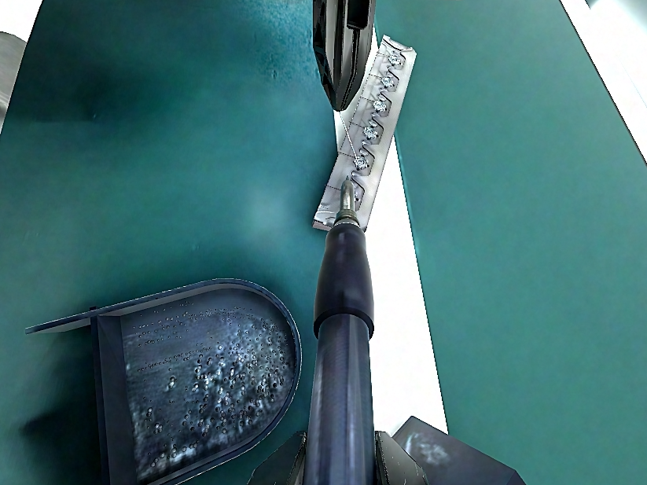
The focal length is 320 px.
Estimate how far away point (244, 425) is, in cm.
16.2
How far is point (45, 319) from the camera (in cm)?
16.1
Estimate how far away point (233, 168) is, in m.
0.221
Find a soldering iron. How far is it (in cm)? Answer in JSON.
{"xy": [344, 414], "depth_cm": 7.4}
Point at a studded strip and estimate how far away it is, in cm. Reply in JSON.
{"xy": [373, 154], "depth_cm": 24.1}
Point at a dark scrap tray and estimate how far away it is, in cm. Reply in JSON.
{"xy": [166, 353], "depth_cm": 16.6}
